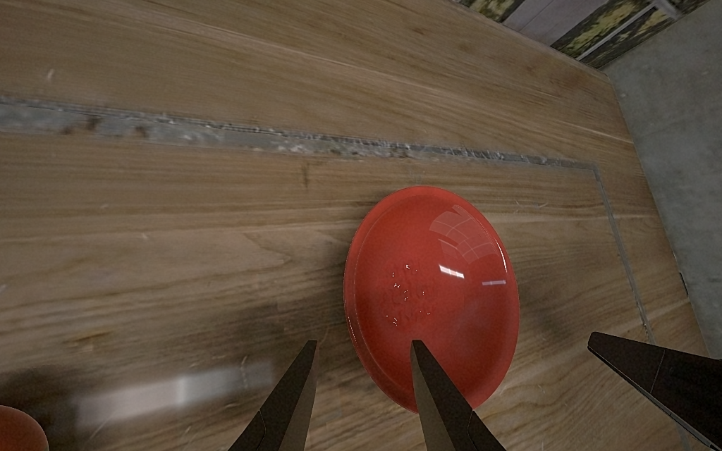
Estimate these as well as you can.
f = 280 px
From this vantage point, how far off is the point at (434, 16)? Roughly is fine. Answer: 38 cm.
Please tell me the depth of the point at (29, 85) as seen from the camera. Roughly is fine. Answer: 17 cm.
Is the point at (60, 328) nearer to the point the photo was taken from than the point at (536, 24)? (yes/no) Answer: Yes.
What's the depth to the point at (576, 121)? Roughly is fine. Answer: 51 cm.
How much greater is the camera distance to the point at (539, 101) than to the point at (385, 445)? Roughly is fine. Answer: 25 cm.
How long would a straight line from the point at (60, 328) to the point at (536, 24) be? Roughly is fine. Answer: 73 cm.
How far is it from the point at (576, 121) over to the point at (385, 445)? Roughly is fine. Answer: 60 cm.
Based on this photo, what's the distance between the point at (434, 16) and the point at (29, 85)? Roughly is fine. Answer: 43 cm.
